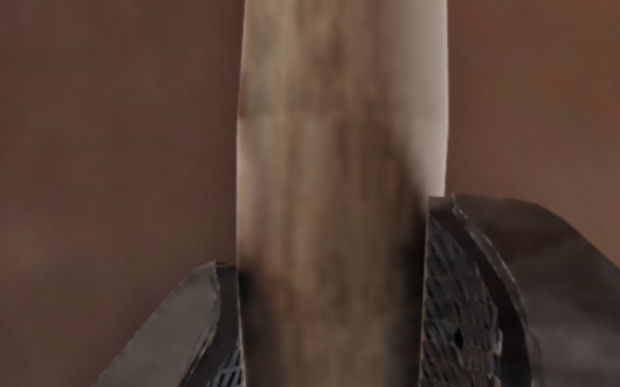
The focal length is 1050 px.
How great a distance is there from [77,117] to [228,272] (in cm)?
4.8

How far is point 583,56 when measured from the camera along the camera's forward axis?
19.9 centimetres

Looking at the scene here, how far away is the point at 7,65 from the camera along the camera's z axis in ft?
0.497

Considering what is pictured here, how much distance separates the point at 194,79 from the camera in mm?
164

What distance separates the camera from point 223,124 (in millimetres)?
166

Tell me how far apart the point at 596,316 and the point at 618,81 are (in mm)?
125

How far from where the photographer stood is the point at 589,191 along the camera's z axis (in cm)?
19.8

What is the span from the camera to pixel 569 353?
0.085 m

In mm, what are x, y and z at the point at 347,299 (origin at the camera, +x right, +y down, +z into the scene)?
(4, 12, 117)

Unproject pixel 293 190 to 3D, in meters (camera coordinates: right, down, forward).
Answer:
(-0.002, 0.000, 0.117)

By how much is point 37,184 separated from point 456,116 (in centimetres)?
7.4

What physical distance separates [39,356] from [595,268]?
0.089m

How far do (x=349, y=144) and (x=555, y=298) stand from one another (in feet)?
0.113

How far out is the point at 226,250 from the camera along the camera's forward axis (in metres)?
0.164

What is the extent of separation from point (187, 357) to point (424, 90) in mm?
40

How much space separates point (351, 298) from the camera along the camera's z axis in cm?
11.7

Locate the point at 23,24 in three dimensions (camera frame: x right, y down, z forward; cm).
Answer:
(-4.2, -2.5, 15.3)

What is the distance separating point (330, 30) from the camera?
0.379 ft
